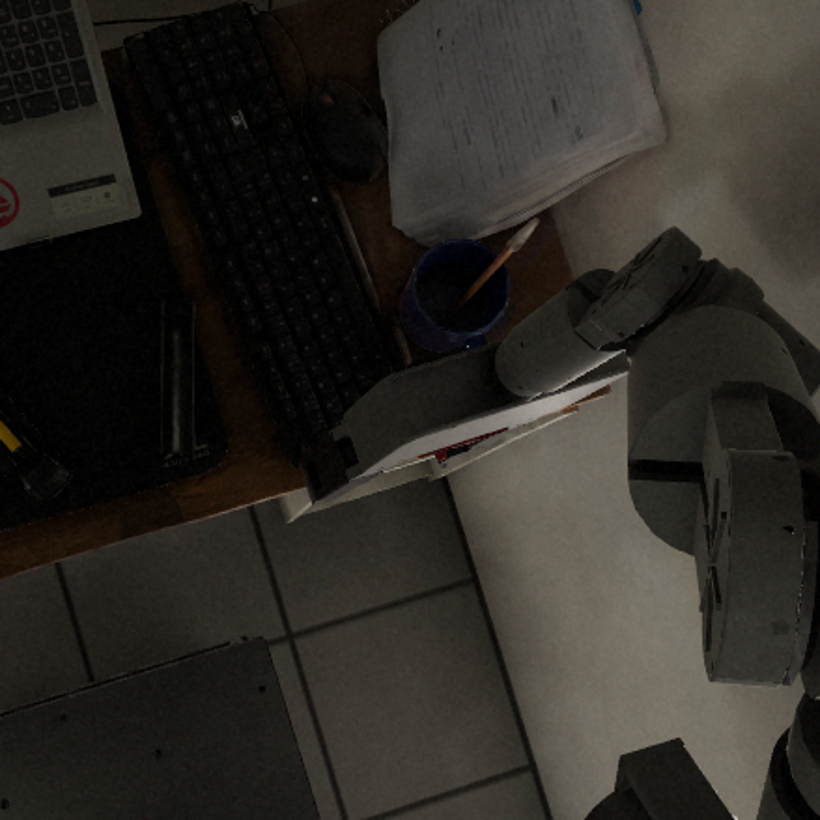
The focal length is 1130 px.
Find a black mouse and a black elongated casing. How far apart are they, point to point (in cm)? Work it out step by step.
Black mouse: at (353, 137), depth ≈ 104.7 cm
Black elongated casing: at (176, 417), depth ≈ 101.4 cm
Difference across the image ≈ 30.8 cm
Depth difference = 104.7 - 101.4 = 3.3 cm
Straight-line distance = √(difference across the image² + depth difference²) = √(30.8² + 3.3²) = 31.0 cm
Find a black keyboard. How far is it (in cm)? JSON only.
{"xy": [262, 279], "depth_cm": 103.0}
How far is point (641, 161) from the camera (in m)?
0.894
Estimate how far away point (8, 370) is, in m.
1.017
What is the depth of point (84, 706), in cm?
135.0
